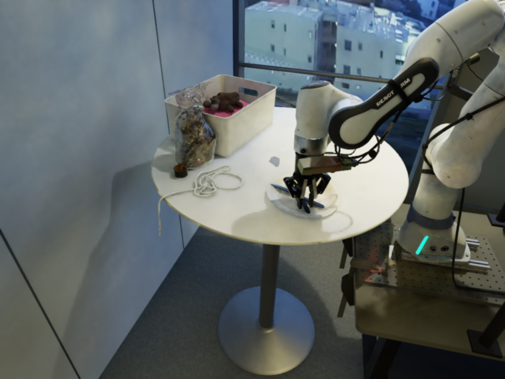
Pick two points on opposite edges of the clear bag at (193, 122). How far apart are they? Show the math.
Physical span ≈ 26.8 cm
Endpoints: (190, 86), (198, 167)
Apparent span = √((198 - 190)² + (167 - 86)²) = 81 px
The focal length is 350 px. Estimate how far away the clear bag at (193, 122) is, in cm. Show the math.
Depth = focal length × physical span / apparent span = 350 × 26.8 / 81 = 115.8 cm
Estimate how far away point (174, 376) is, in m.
1.704
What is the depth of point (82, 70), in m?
1.200
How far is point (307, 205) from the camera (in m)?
1.056
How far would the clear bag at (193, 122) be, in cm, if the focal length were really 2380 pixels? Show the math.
Depth = focal length × physical span / apparent span = 2380 × 26.8 / 81 = 787.5 cm
